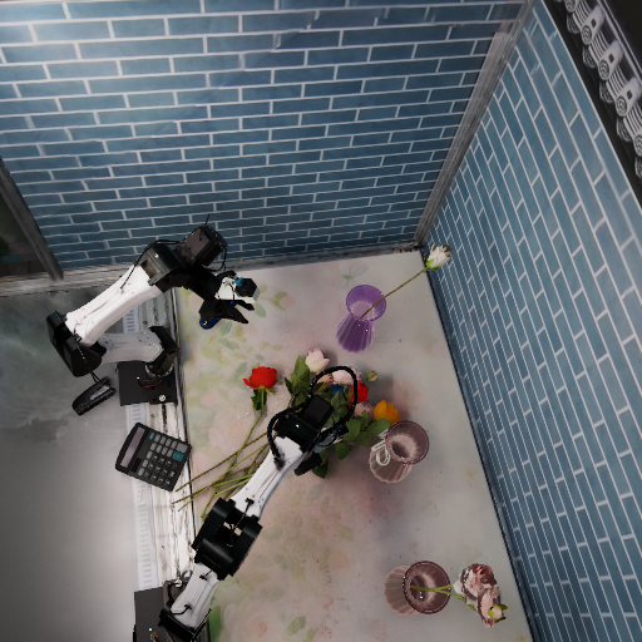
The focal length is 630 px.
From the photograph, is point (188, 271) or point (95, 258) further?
point (95, 258)

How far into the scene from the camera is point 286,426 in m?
1.22

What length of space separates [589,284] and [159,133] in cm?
88.3

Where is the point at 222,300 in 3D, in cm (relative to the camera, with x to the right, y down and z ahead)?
(-20.7, -4.4, 132.0)

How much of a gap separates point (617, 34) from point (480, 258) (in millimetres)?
636

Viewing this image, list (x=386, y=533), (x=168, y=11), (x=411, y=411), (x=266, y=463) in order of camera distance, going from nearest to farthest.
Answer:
(x=168, y=11) → (x=266, y=463) → (x=386, y=533) → (x=411, y=411)

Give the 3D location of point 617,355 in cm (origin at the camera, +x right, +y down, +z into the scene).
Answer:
(48.4, 5.6, 102.3)

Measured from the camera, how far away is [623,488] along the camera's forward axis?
1.06 metres

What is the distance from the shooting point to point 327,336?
1.69m

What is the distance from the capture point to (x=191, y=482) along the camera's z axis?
4.854 feet

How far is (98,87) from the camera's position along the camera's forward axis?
1153mm

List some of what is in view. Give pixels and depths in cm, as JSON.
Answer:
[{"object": "pale pink flower", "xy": [472, 578], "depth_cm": 114.4}, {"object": "calculator", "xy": [153, 465], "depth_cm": 147.7}, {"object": "black stapler", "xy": [84, 398], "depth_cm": 152.6}, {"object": "translucent glass vase", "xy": [400, 603], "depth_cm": 133.3}, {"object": "reddish glass vase", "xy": [394, 458], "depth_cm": 134.9}]

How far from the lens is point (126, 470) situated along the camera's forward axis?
146.0cm

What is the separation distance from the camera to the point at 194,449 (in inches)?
60.22

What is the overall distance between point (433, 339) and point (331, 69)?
0.79m

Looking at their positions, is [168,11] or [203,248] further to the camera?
[203,248]

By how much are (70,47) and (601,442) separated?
3.745 feet

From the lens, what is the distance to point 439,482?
155.5 cm
